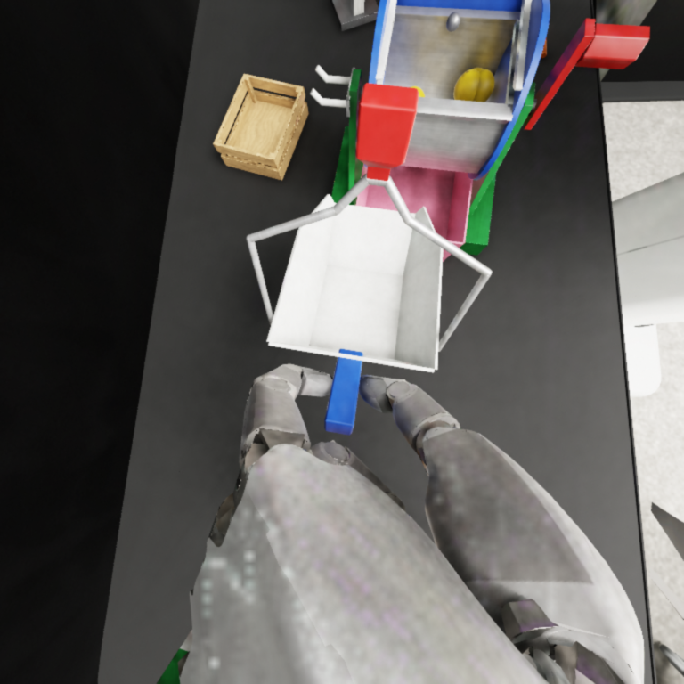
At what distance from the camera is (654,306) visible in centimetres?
40.5

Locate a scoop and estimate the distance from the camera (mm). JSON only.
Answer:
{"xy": [379, 273], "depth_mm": 213}

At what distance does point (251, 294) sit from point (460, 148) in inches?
10.67

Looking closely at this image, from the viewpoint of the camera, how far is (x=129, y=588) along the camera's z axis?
0.967 ft

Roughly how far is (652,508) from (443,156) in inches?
59.96

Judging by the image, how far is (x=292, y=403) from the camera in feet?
0.33

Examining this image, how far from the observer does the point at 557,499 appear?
278mm

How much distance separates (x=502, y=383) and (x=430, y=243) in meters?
0.21

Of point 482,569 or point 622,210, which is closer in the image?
point 482,569

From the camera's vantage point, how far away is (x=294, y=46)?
0.38m

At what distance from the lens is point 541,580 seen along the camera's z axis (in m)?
0.06

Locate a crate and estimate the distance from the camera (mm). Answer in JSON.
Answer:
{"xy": [260, 141], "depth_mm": 355}

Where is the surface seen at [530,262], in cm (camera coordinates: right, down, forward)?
(23.9, -10.1, 31.4)

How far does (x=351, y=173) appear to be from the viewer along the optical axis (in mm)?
277

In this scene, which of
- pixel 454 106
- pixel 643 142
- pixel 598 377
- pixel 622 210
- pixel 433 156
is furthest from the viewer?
pixel 643 142

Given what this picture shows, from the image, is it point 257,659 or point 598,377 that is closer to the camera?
point 257,659

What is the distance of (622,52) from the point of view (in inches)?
6.43

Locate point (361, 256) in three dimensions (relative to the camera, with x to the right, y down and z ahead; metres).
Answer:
(0.016, -0.073, 0.211)

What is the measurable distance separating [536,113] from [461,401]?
10.90 inches
